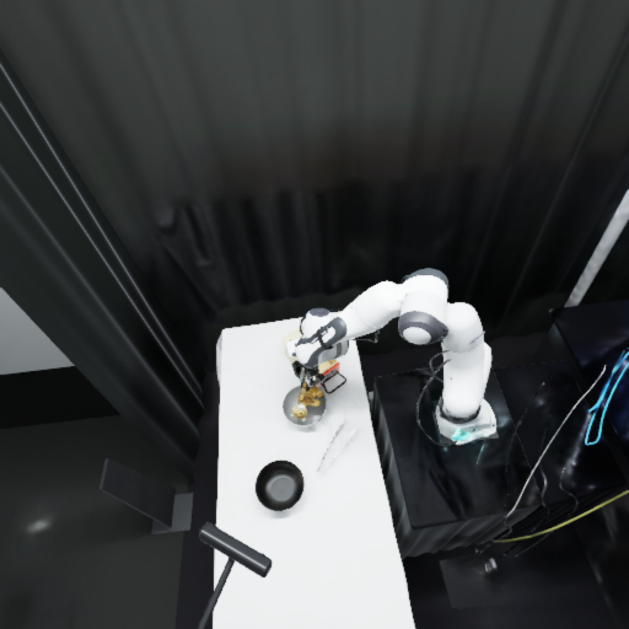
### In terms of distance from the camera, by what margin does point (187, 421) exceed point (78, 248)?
About 0.85 m.

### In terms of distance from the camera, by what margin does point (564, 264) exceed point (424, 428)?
About 0.63 m.

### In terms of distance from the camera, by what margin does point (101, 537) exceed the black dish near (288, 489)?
About 0.65 m.

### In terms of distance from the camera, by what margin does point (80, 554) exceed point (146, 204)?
About 0.48 m.

